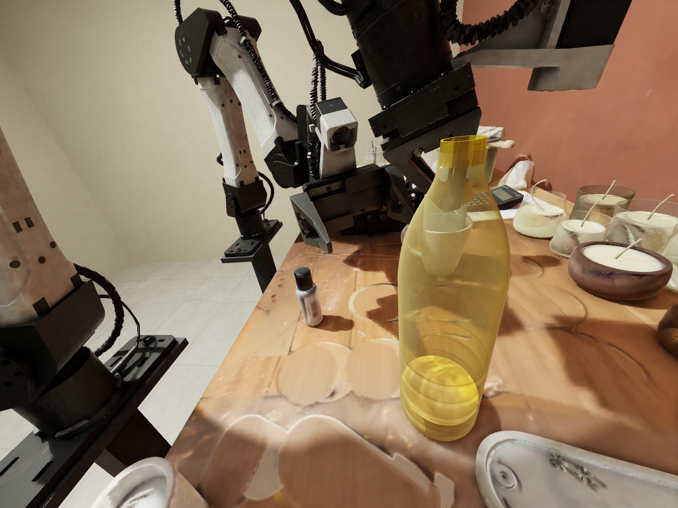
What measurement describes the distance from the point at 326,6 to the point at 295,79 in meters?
1.79

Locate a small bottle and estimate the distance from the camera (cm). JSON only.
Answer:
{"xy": [312, 317], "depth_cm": 34.3}

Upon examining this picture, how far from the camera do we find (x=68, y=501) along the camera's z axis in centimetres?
88.4

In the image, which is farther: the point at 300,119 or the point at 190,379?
the point at 190,379

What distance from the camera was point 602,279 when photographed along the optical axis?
1.029 feet

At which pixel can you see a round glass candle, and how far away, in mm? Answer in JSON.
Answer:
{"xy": [536, 219], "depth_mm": 465}

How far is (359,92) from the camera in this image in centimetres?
163.0

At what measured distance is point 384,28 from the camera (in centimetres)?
15.6

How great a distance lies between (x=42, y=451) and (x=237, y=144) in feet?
1.62

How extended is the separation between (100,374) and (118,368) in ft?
0.12

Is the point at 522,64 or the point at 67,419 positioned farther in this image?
the point at 67,419

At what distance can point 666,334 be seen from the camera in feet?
0.82

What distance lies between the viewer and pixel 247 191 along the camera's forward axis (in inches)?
21.67

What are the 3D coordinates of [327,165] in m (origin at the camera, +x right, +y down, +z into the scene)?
(-0.014, -0.105, 0.292)

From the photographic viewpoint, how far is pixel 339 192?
0.32m

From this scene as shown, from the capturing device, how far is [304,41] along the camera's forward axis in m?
1.53

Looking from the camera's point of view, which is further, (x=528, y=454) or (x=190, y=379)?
(x=190, y=379)

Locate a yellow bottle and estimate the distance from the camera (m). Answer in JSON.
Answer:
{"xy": [447, 330], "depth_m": 0.148}

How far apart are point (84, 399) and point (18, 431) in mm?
1664

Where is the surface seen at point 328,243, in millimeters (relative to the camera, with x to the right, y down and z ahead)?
(-11, -10, 248)
